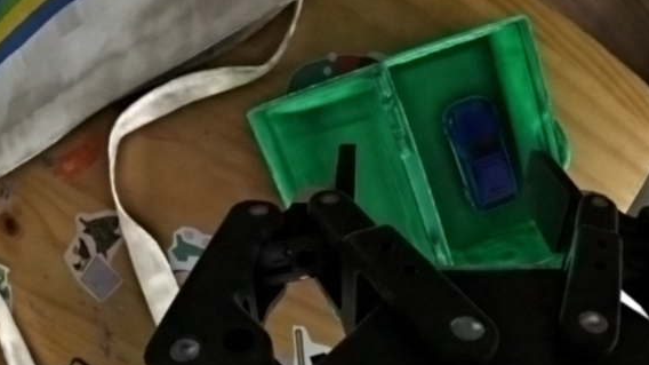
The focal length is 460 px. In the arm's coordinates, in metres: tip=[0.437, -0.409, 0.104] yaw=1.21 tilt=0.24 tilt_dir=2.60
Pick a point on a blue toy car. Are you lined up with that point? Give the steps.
Blue toy car: at (480, 139)
Where the gripper would land: (403, 125)
Gap right in the image: about 0.042 m
Gap up in the image: about -0.004 m
Image right, in the arm's axes = (cos(yaw), sin(yaw)) = (cos(1.21), sin(1.21)) = (0.353, 0.936)
Image up, in the arm's axes = (-sin(yaw), cos(yaw)) = (-0.936, 0.353)
Move = gap right * image right + gap up * image up = 0.042 * (0.353, 0.936) + (-0.004) * (-0.936, 0.353) = (0.019, 0.038) m
New position = tip + move = (0.437, -0.409) + (0.019, 0.038) = (0.456, -0.371) m
Distance to move = sqrt(0.019^2 + 0.038^2) = 0.042 m
Lined up (within 0.02 m)? 0.042 >= 0.02, so no
